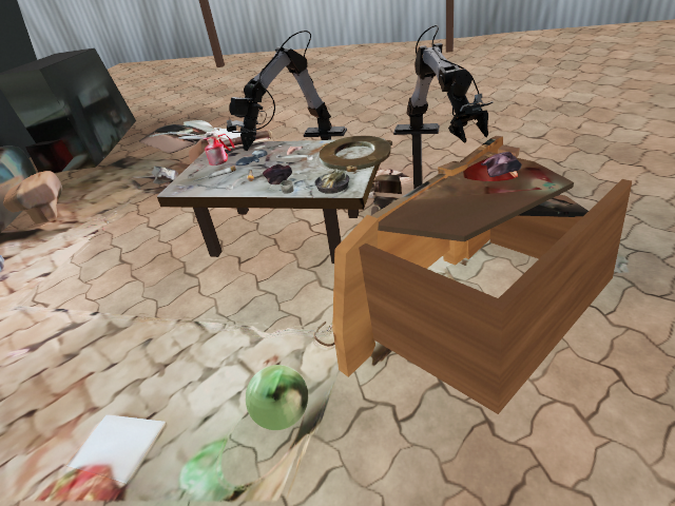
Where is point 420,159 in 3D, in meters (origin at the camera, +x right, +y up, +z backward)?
(0.409, 0.461, -2.313)

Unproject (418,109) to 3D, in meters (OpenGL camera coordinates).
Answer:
(0.367, 0.655, -2.130)

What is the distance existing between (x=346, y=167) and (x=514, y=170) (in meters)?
0.684

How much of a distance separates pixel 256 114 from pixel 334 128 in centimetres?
46.6

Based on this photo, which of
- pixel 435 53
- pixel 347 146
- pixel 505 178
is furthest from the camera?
pixel 347 146

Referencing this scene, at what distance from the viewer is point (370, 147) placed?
2.145m

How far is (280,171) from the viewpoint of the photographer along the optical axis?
78.67 inches

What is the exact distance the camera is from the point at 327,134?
7.648 feet

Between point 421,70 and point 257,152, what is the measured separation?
84.6 centimetres

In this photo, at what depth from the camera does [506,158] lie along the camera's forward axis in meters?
1.609

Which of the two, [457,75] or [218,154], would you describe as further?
[218,154]

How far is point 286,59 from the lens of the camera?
2031 millimetres

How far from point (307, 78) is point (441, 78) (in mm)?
708

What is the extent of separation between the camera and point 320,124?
232.2cm

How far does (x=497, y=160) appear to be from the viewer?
1.607 metres

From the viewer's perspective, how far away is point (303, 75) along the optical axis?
2.120 m

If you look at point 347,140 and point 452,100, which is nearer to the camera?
point 452,100
